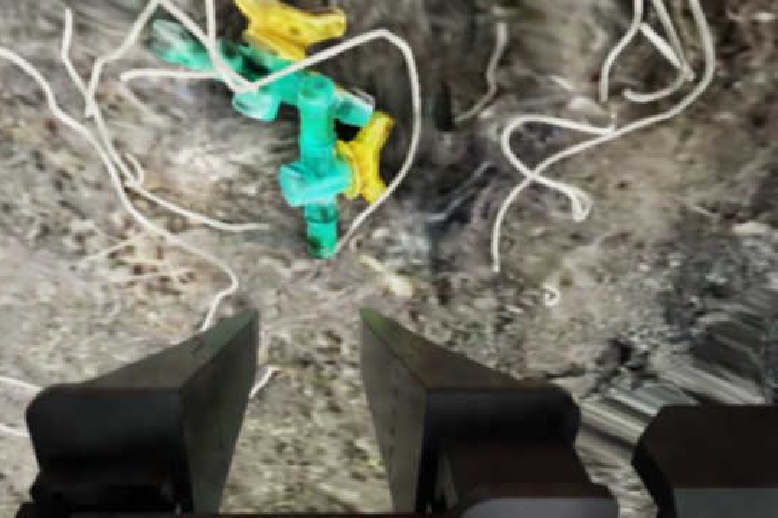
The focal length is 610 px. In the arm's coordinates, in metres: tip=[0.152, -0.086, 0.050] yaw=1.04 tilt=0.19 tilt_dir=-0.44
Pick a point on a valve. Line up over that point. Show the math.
Valve: pixel (326, 171)
Going straight down, the gripper lands at: (307, 147)
Error right in the picture ≈ 0.009 m
Error up in the picture ≈ -0.012 m
Picture right, in the arm's axes = (cos(yaw), sin(yaw)) = (cos(1.04), sin(1.04)) = (0.506, 0.862)
Picture up, in the arm's axes = (-sin(yaw), cos(yaw)) = (-0.862, 0.506)
Move = error right × picture right + error up × picture up = 0.009 × (0.506, 0.862) + (-0.012) × (-0.862, 0.506) = (0.015, 0.002) m
Target = tip + move = (0.152, -0.086) + (0.015, 0.002) = (0.167, -0.084) m
Distance to move = √(0.015² + 0.002²) = 0.015 m
Lined up already (within 0.02 m)? 0.015 < 0.02, so yes
